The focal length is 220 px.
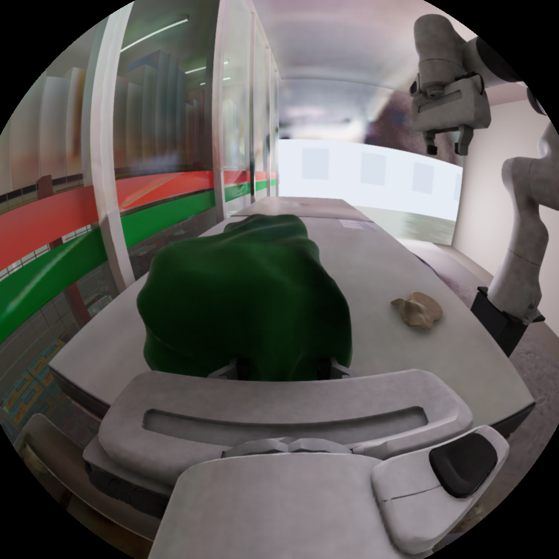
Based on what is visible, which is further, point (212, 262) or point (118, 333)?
point (118, 333)

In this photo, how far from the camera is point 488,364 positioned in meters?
0.21

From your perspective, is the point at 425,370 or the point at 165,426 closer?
the point at 165,426

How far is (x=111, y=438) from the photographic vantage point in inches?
2.26

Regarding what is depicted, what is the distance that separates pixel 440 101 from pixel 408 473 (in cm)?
44.3

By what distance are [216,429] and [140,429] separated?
0.04m

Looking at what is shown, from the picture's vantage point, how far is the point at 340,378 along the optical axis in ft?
0.47

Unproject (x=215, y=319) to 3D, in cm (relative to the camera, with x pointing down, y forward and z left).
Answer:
(2.9, 14.9, 4.6)

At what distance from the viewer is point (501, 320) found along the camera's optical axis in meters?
0.32

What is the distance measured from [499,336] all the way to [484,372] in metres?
0.24

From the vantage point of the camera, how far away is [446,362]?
0.24m

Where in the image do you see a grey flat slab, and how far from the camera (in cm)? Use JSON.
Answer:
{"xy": [337, 205], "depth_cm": 160.1}

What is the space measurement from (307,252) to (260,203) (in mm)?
1518

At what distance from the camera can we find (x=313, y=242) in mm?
280

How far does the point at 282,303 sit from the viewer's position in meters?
0.15

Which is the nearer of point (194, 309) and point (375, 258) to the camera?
point (194, 309)

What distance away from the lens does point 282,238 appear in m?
0.27

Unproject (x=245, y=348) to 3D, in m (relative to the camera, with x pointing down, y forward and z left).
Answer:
(0.050, 0.152, 0.025)
